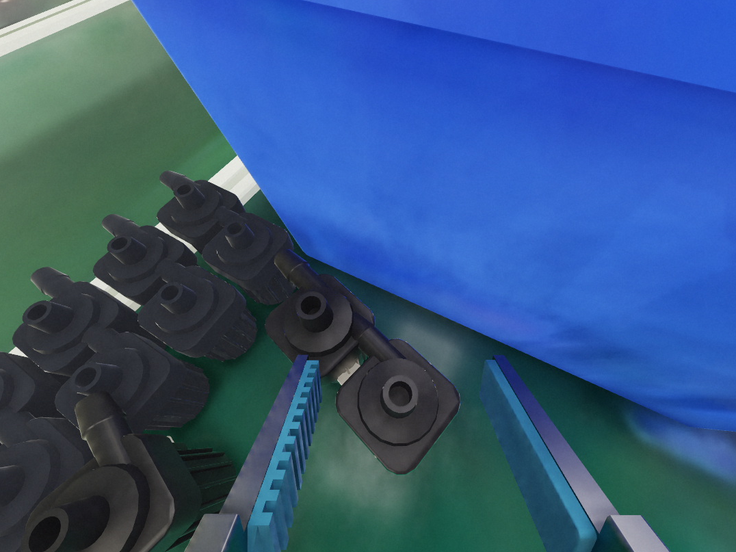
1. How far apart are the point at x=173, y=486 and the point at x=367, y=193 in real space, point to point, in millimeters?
130 millimeters
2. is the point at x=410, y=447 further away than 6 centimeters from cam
yes
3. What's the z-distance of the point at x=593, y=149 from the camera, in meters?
0.064 meters
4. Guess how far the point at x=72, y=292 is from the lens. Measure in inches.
6.3 inches
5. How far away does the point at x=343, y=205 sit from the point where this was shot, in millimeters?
139 millimeters
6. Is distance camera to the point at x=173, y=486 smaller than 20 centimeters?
yes
